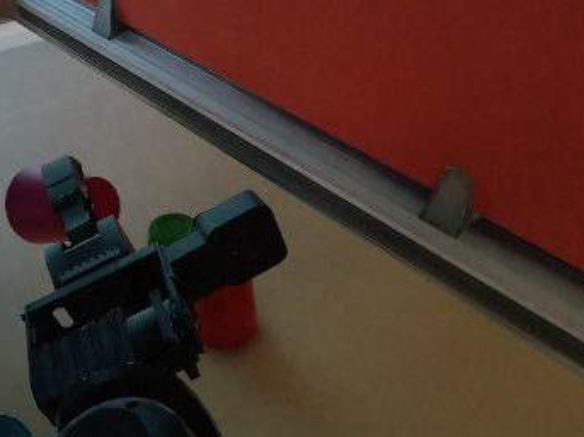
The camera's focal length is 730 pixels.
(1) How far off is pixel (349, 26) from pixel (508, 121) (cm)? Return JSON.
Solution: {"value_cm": 22.2}
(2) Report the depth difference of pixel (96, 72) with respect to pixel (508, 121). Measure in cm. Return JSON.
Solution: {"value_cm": 44.9}
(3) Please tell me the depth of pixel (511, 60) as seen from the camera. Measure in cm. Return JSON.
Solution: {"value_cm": 73.8}
